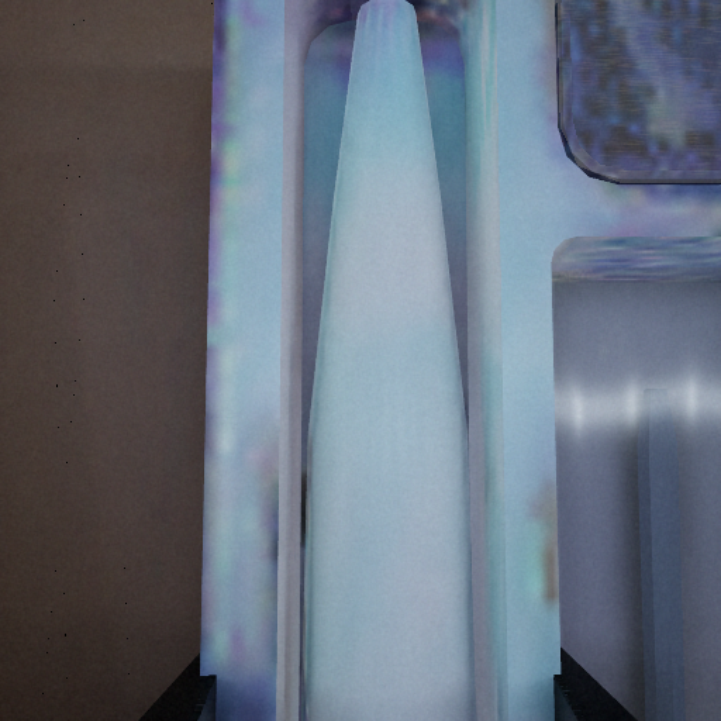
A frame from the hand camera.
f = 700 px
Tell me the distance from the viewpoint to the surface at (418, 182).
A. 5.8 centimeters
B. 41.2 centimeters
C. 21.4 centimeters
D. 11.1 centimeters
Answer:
D
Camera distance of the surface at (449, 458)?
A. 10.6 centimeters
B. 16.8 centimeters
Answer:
A
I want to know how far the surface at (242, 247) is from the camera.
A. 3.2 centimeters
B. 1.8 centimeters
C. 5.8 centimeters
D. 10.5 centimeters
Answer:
D
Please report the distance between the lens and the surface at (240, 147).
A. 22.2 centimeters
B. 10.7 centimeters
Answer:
B
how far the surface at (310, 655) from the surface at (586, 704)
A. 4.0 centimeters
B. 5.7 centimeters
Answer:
A
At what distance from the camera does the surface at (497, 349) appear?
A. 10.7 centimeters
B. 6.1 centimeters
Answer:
A
